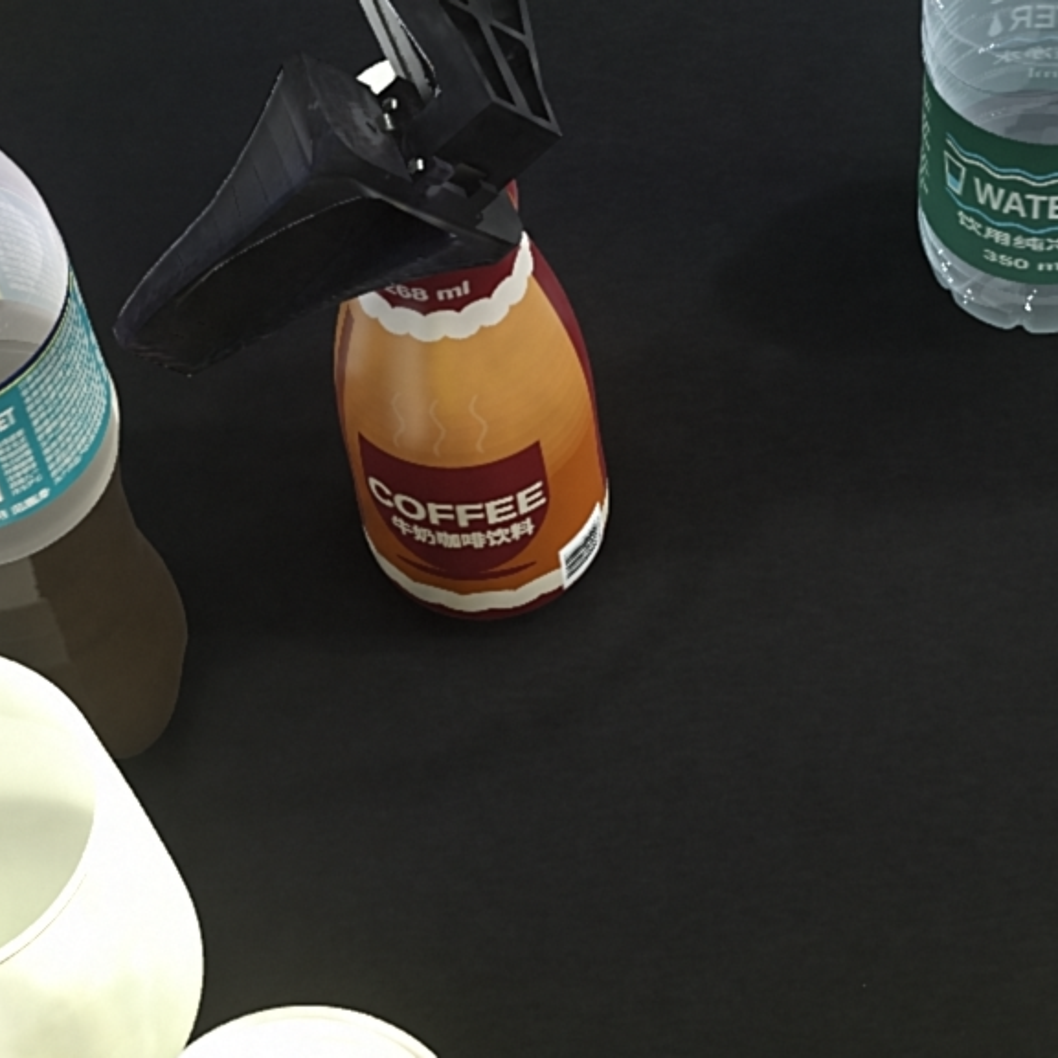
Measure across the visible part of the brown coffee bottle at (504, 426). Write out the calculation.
Real span ≈ 5.9 cm
Edge pixels: (349, 461), (596, 406)
Span in pixels = √((596 - 349)² + (461 - 406)²) = 253 px
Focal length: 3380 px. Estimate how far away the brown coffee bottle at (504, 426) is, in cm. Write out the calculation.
Distance from the camera = focal length × real span / span in pixels = 3380 × 5.9 / 253 = 78.8 cm
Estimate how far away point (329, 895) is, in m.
0.786
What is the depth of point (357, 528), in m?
0.841
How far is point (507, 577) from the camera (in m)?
0.801
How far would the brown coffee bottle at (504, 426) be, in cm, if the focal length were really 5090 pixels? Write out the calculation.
Distance from the camera = focal length × real span / span in pixels = 5090 × 5.9 / 253 = 118.7 cm
